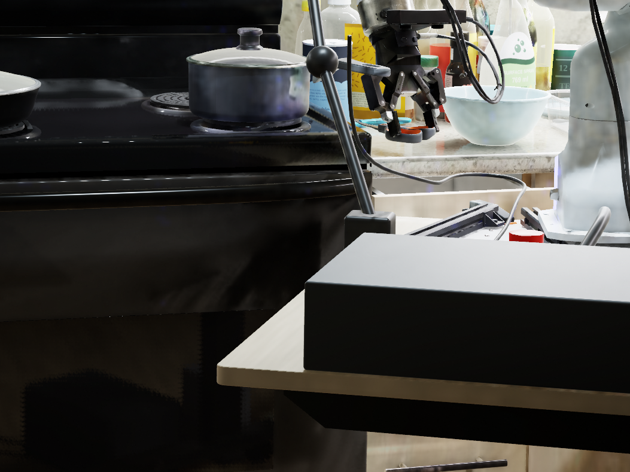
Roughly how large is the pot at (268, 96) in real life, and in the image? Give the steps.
Actual span ≈ 18.3 cm
Edge pixels: (189, 91), (309, 95)
Span in the image = √((309 − 189)² + (95 − 91)²) = 120 px
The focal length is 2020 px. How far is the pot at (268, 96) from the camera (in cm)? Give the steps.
Distance from the camera = focal length × actual span / span in the image = 2020 × 18.3 / 120 = 308.1 cm
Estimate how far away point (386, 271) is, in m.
2.029
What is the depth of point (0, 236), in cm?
287.1
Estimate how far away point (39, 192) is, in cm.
284.1
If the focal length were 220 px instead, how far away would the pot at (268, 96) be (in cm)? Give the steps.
Distance from the camera = focal length × actual span / span in the image = 220 × 18.3 / 120 = 33.5 cm
